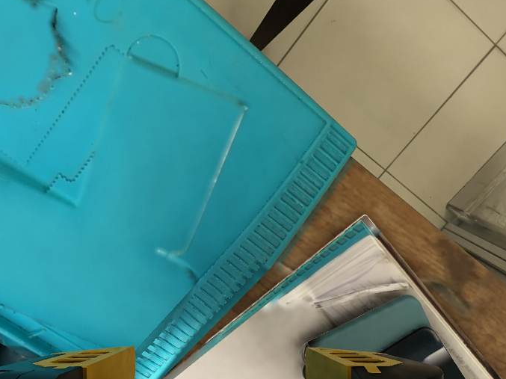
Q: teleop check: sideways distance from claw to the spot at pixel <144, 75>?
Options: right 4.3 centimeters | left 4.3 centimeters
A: left 4.3 centimeters
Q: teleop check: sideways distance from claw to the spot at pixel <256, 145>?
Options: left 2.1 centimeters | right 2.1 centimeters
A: right 2.1 centimeters
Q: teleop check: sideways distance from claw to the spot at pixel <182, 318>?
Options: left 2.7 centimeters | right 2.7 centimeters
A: left 2.7 centimeters
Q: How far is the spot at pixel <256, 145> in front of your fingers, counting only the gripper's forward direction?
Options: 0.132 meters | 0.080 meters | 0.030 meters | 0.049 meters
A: 0.049 meters
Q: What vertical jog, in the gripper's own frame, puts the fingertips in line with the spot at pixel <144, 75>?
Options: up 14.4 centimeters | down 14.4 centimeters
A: up 14.4 centimeters
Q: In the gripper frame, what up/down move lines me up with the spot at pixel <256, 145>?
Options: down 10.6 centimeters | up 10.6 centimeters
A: up 10.6 centimeters
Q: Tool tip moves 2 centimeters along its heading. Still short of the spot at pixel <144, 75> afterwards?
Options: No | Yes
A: Yes
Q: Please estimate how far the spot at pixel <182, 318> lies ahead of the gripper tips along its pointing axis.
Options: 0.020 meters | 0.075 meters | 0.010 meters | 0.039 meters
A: 0.075 meters
